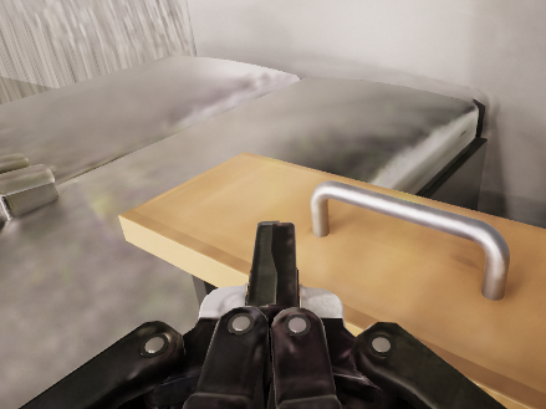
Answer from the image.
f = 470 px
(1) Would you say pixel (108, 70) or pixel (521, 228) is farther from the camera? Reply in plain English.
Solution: Pixel (108, 70) is further away.
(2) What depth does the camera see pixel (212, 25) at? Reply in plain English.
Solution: Pixel (212, 25) sits about 134.4 cm away.
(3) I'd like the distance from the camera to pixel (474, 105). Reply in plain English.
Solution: It's 84.5 cm away.
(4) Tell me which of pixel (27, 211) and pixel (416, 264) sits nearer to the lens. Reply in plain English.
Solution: Pixel (416, 264) is the nearer one.
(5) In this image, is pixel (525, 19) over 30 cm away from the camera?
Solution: yes
